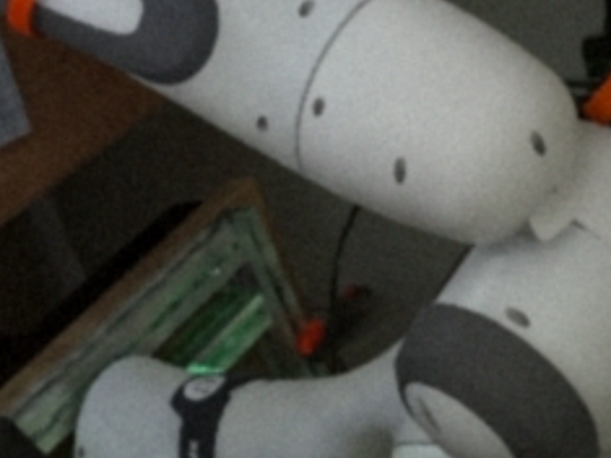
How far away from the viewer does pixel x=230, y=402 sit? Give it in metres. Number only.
1.22

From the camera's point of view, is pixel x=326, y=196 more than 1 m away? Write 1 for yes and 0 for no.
1

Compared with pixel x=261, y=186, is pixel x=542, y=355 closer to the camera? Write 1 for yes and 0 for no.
1

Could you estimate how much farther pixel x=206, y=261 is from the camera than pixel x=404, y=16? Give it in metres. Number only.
0.66

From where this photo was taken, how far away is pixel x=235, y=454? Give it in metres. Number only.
1.19

